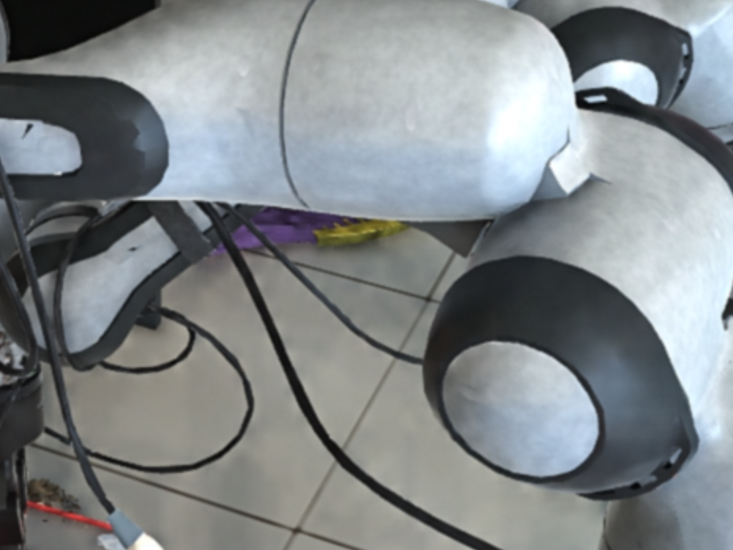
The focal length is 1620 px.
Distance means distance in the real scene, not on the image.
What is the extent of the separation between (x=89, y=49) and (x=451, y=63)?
0.547 feet

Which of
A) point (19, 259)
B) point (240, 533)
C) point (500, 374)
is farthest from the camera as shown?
point (240, 533)

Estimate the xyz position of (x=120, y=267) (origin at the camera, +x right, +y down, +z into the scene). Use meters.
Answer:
(-0.170, -0.006, 1.115)

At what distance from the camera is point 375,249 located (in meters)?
1.919

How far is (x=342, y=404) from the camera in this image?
168.9 cm

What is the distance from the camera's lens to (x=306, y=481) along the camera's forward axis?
5.221ft

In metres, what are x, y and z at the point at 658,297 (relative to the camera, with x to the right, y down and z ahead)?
(0.120, 0.009, 0.683)

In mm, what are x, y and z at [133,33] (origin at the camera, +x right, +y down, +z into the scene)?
(-106, -110, 731)

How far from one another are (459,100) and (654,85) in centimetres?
46.6

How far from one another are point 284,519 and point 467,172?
905 millimetres

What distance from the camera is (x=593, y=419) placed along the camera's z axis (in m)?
0.660

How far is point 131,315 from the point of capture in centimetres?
113.2

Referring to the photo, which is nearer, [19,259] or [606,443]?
[606,443]

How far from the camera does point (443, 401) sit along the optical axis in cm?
69.0

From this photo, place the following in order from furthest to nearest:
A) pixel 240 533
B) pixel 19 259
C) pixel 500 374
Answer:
pixel 240 533
pixel 19 259
pixel 500 374

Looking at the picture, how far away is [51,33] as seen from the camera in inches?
62.52

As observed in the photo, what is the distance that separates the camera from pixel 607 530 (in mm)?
792

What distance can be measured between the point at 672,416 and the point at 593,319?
0.059 m

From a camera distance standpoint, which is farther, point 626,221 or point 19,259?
point 19,259

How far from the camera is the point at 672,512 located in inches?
29.02

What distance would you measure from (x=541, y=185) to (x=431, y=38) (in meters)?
0.081

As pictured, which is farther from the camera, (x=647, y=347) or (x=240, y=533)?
(x=240, y=533)

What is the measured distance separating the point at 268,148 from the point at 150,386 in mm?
1001
